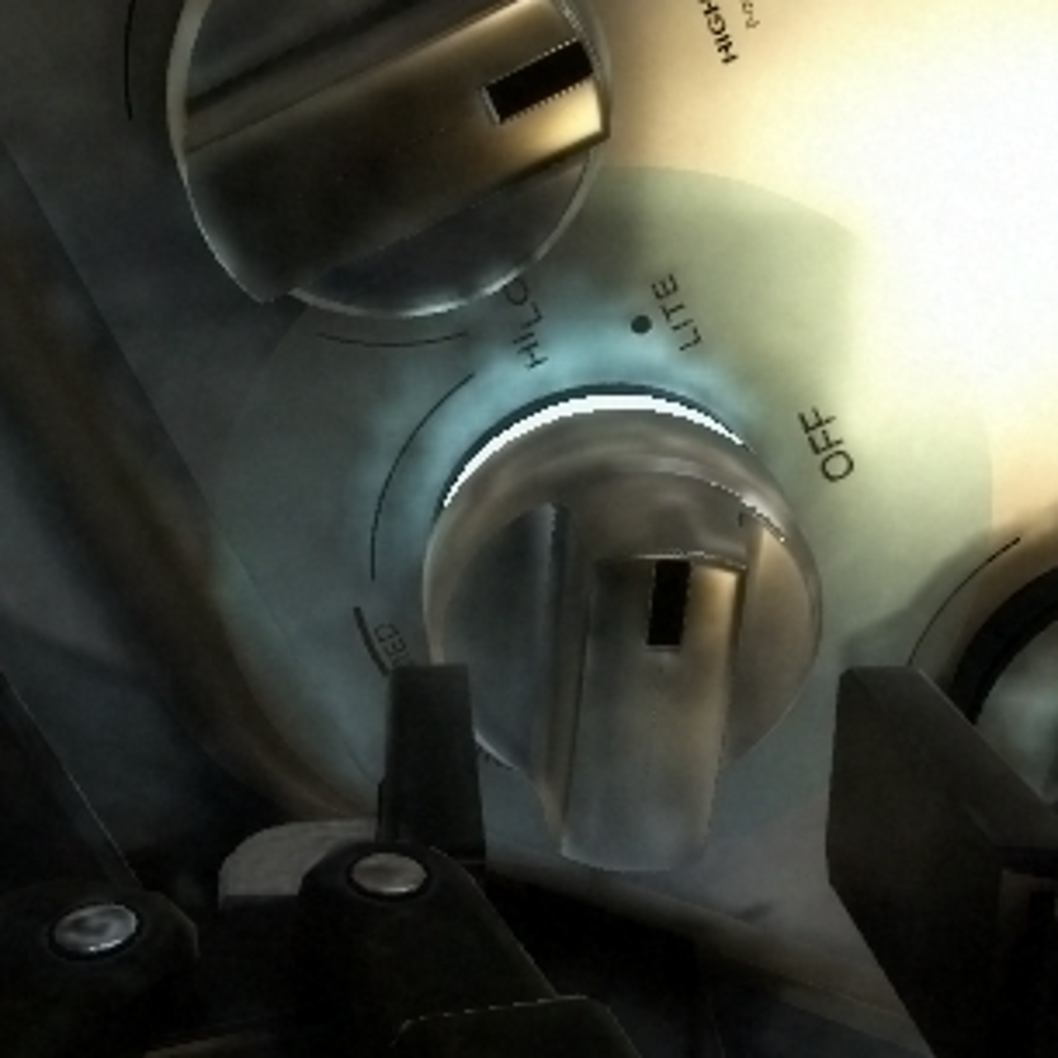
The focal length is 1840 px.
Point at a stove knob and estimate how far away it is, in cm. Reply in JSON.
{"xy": [591, 688], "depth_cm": 18.0}
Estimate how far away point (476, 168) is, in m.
0.158
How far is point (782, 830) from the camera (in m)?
0.234
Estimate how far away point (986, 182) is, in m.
0.201
